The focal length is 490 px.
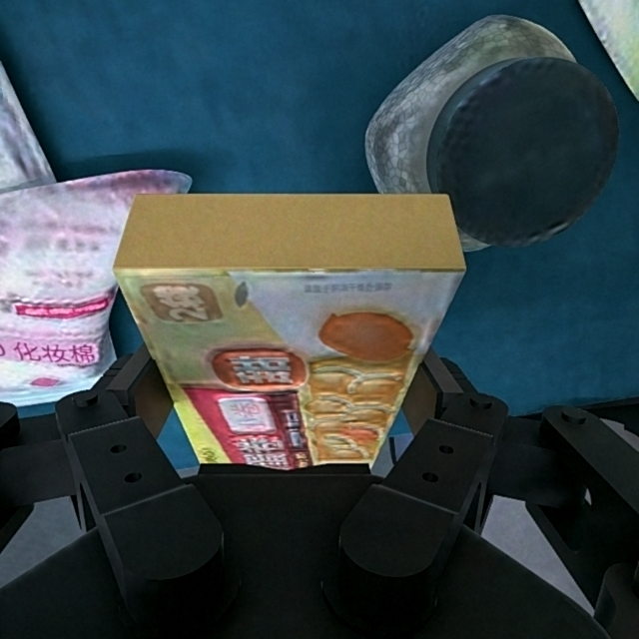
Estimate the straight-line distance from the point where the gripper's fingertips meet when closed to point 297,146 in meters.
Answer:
0.153

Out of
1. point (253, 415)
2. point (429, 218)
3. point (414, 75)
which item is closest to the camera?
point (429, 218)

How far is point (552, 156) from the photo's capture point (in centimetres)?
17.6

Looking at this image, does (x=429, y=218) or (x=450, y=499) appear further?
(x=429, y=218)

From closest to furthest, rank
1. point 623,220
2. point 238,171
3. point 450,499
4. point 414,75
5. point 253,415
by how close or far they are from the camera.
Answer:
point 450,499
point 253,415
point 414,75
point 238,171
point 623,220

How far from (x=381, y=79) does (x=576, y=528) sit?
0.225 metres

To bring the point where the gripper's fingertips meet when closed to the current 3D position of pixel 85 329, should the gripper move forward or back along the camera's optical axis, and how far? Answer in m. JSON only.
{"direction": "forward", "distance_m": 0.116}

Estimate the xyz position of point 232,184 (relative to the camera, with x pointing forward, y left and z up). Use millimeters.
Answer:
(271, 48, 74)

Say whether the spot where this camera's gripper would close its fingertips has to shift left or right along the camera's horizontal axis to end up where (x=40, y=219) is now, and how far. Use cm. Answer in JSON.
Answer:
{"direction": "left", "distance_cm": 12.1}

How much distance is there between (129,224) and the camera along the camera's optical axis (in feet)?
0.360

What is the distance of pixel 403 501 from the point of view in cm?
6.8

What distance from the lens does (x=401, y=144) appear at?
198 mm

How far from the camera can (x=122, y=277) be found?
10.4 centimetres

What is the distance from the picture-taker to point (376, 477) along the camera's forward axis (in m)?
0.087

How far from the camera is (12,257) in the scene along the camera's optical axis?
0.779ft

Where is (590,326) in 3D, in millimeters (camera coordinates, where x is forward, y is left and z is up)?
(323, -177, -5)

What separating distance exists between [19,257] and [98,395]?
0.167 m

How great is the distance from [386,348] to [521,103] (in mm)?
104

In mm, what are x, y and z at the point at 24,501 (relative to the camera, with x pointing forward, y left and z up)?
(103, 61, -38)

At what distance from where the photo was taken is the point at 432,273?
104 millimetres

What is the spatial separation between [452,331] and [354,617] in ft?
0.901

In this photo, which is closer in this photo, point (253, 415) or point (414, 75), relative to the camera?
point (253, 415)

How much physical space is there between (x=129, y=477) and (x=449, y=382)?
0.079 metres

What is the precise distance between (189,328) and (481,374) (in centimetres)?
26.1

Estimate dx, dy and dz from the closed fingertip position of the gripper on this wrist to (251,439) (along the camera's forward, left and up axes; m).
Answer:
(0.022, 0.015, -0.028)

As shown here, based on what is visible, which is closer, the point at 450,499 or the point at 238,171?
the point at 450,499

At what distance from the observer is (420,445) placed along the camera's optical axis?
0.086m
